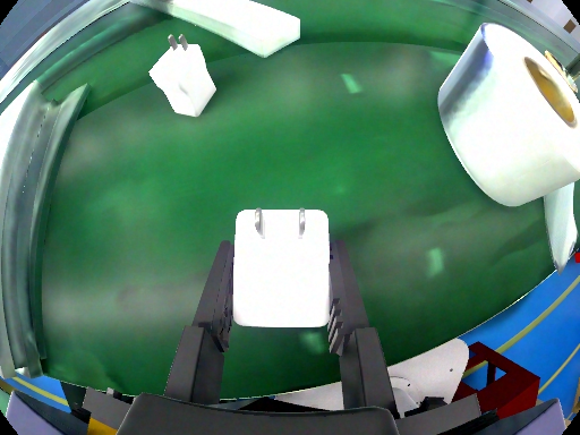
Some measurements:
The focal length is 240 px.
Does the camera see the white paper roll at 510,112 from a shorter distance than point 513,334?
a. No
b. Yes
b
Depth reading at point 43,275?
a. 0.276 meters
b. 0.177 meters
b
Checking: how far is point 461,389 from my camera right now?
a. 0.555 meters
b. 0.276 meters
a
